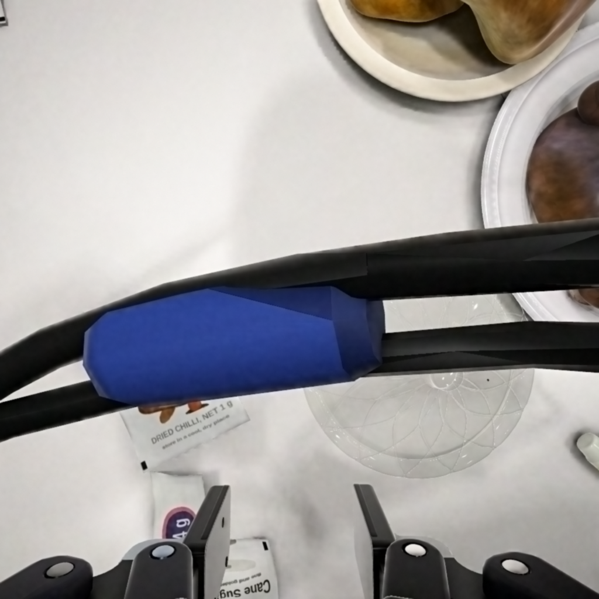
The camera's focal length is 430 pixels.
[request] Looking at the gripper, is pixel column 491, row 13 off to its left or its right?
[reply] Right
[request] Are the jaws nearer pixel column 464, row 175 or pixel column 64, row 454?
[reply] Pixel column 64, row 454
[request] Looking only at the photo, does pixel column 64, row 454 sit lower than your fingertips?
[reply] No
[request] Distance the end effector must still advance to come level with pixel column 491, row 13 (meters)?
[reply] 0.04 meters
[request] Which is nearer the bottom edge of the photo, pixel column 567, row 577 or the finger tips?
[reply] Pixel column 567, row 577
